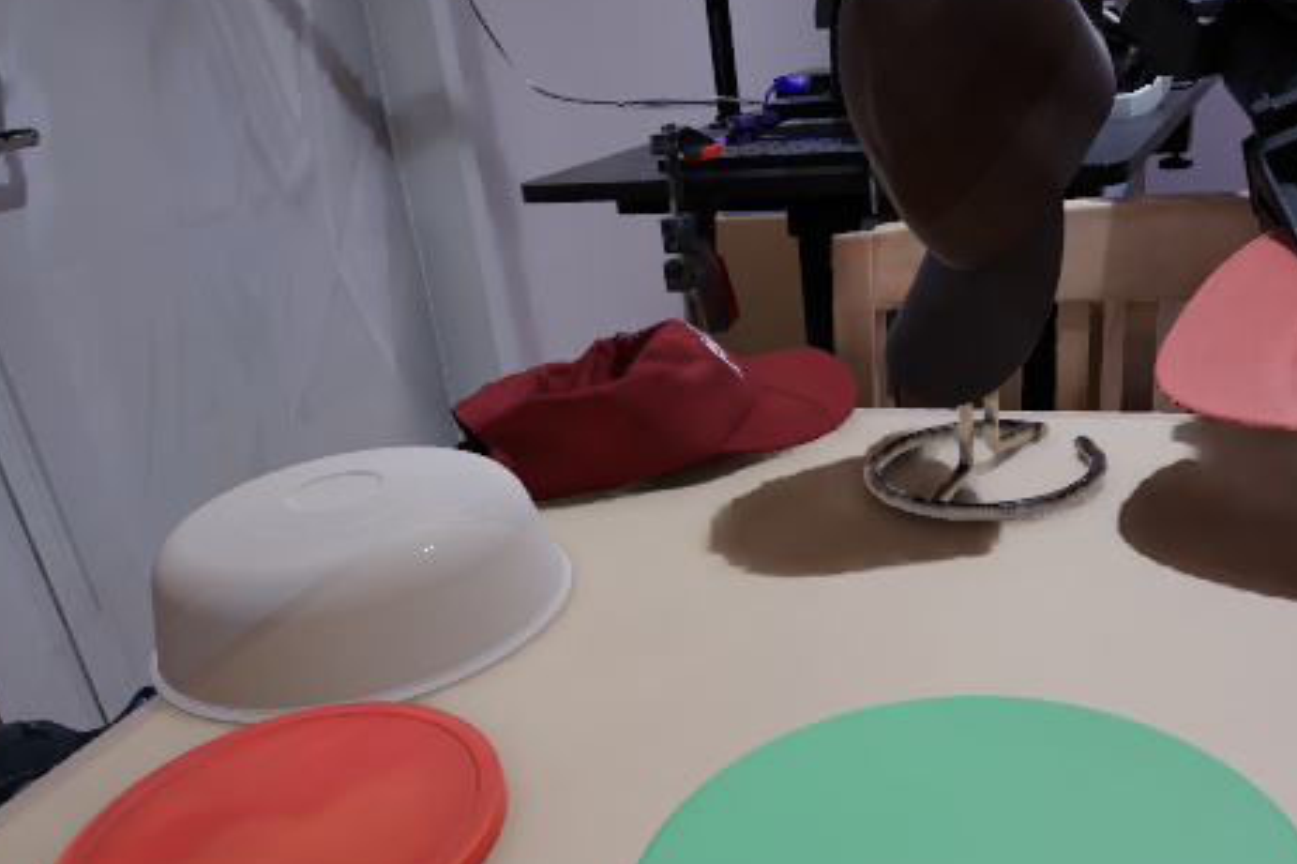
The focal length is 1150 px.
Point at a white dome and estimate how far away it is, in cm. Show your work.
Position in the image: (316, 550)
Opposite edges: (152, 609), (562, 551)
Size in pixels = √((562 − 152)² + (609 − 551)²) = 414 px
Physical size ≈ 18.3 cm
Depth = focal length × physical size ÷ size in pixels = 1150 × 18.3 ÷ 414 = 50.8 cm
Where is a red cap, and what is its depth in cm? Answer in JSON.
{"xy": [645, 432], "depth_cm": 66.7}
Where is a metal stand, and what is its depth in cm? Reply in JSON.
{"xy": [941, 507], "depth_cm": 60.4}
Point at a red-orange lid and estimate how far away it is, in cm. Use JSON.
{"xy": [209, 862], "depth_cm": 40.1}
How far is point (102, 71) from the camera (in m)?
1.450
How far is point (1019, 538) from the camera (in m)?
0.580
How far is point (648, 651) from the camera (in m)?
0.517
